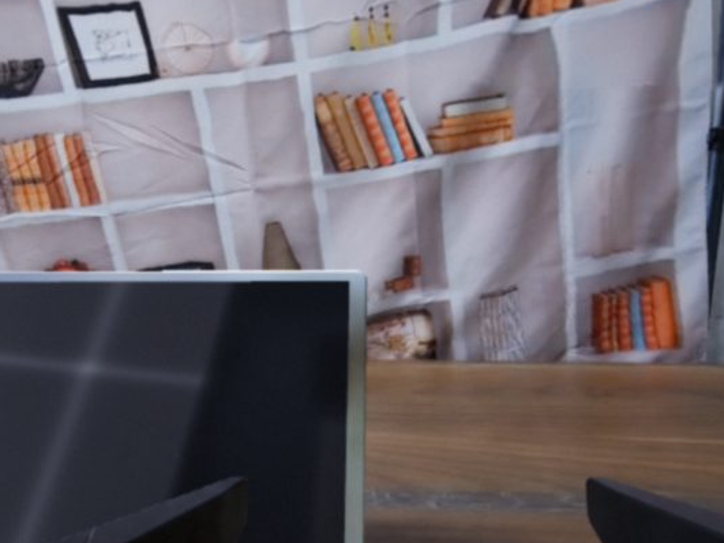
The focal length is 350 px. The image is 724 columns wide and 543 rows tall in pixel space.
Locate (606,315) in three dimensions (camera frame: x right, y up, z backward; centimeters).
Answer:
(39.3, -7.1, -53.3)

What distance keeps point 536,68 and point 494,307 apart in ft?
1.16

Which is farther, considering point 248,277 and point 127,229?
point 127,229

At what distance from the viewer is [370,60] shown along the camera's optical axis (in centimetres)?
49.4

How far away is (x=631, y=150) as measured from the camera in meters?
0.48

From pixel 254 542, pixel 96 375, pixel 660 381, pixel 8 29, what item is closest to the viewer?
pixel 254 542

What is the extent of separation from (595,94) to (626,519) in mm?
583

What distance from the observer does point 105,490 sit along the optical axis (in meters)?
0.17

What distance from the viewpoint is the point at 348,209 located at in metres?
0.54

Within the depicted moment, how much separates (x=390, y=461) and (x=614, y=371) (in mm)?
374

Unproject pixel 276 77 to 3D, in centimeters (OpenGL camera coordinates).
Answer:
(-11.8, 27.4, -50.8)

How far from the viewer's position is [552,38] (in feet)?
1.54

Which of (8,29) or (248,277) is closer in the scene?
(248,277)

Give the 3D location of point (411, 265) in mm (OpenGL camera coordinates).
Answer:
(78, 10, -535)

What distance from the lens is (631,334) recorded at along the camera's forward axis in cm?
53.6

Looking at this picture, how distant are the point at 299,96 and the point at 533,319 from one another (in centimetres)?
49.1

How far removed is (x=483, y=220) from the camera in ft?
1.72

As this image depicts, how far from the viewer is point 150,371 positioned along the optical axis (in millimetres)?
175

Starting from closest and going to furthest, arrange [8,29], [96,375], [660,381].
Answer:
[96,375] → [660,381] → [8,29]

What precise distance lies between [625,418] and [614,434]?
41mm

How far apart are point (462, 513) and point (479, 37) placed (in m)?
0.55

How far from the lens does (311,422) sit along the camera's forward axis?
0.16 metres

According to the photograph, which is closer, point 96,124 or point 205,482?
point 205,482
